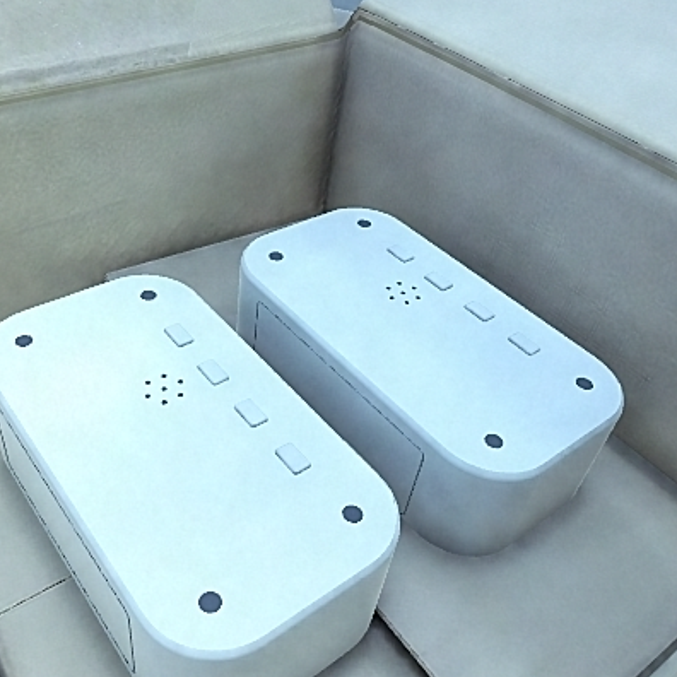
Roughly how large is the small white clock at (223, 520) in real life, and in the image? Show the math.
Actual size ≈ 13.9 cm
Endpoints: (86, 289), (315, 675)
Apparent size = √((315 − 86)² + (675 − 289)²) = 449 px
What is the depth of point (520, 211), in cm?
28.3
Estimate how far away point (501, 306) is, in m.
0.264
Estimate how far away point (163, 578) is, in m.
0.176
